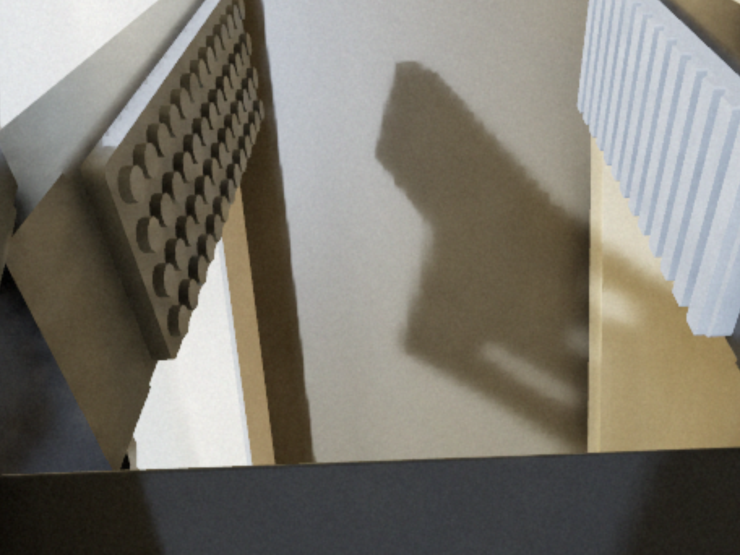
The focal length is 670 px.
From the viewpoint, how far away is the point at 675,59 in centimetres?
6.4

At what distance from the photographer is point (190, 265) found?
0.071 m

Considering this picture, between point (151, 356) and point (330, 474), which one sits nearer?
point (330, 474)

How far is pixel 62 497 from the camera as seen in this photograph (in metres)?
0.028

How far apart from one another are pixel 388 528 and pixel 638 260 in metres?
0.125

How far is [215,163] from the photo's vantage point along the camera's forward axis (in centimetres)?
7.9

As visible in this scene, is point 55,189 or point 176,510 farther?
point 55,189

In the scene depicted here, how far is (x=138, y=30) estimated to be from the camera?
0.251ft

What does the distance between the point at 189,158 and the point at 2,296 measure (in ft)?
0.095

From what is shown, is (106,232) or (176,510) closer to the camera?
(176,510)

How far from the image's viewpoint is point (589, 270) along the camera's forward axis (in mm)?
148

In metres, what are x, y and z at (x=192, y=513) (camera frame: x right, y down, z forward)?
(-0.007, 0.009, 0.027)

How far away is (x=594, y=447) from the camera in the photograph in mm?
150

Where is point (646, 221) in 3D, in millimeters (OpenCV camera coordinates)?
(32, -6, 75)

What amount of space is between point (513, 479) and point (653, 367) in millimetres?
128

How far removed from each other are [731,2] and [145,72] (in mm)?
62

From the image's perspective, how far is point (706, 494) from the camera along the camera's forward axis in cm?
2.6

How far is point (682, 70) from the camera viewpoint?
0.064 meters

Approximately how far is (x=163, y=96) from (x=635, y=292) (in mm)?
108

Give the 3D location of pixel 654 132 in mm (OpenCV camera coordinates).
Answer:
(31, -16, 72)
